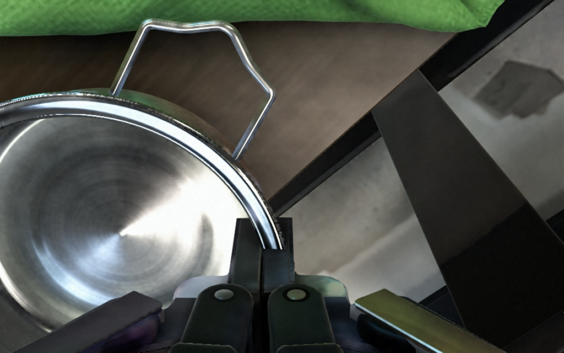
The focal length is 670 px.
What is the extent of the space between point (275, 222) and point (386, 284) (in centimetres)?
93.3

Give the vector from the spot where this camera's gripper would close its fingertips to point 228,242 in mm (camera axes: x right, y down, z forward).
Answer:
(-11, -1, 11)

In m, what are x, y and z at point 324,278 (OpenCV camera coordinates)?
(0.010, 0.024, 0.156)

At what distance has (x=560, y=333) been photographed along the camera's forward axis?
236mm

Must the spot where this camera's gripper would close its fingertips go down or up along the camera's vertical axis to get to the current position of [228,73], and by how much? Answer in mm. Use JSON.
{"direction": "up", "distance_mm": 52}

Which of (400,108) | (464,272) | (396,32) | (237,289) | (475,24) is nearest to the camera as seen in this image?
(237,289)

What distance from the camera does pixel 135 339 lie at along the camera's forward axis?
0.424 feet

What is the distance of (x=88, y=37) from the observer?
19.8 centimetres

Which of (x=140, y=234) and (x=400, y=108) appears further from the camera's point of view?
(x=400, y=108)

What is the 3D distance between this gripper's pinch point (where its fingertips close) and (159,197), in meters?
0.034

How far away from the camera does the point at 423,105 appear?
0.709 meters

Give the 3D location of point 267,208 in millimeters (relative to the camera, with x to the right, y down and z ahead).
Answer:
(-3, 8, 160)

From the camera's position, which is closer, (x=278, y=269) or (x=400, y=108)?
(x=278, y=269)

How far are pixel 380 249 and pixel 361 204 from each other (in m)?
0.083

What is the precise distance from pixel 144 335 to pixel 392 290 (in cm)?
97.2

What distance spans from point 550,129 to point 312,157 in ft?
2.769

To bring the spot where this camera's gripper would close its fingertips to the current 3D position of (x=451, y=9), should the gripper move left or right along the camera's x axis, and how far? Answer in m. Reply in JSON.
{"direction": "right", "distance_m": 0.048}

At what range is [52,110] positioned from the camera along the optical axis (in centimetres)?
15.2

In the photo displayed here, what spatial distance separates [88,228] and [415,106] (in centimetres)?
56.9

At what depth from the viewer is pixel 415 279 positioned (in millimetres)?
1062

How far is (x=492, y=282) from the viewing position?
40.9 cm

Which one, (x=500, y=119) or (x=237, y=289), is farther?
(x=500, y=119)

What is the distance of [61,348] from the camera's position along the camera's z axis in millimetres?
123

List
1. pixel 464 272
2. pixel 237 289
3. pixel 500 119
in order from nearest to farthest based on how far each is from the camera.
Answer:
pixel 237 289 → pixel 464 272 → pixel 500 119

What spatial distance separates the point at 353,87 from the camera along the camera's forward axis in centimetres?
20.4

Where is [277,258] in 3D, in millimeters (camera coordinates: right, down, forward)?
(-1, 19, 160)

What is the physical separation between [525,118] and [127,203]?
34.05 inches
